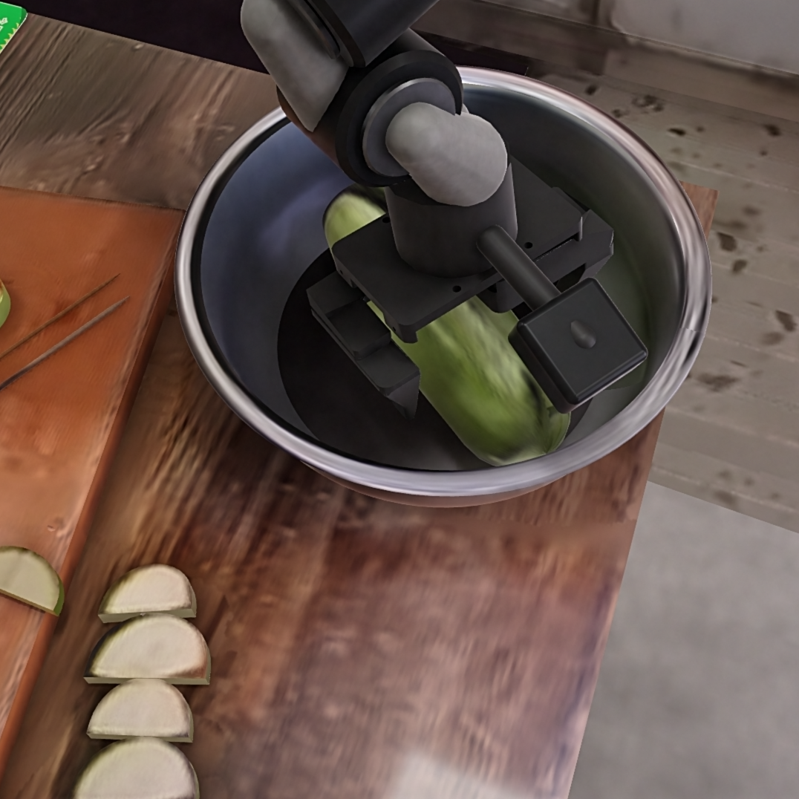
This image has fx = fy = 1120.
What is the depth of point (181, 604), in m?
0.537
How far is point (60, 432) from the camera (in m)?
0.578
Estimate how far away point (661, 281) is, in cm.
60.3
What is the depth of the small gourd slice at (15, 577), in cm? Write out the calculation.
Real span ≈ 2.3 cm
Edge pixels: (8, 595), (27, 548)
Span in pixels = √((27 − 8)² + (595 − 548)²) = 51 px
Depth = focal length × real span ÷ span in pixels = 1120 × 2.3 ÷ 51 = 50.5 cm
